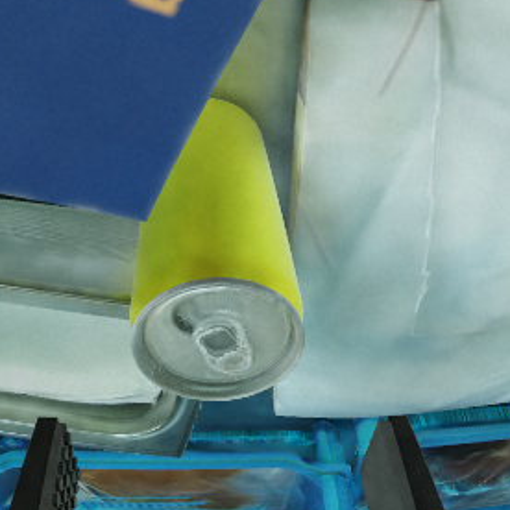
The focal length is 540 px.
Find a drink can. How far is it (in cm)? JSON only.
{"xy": [218, 255], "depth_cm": 14.4}
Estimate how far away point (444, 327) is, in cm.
29.7
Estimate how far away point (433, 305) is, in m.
0.29
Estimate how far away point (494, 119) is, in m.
0.21
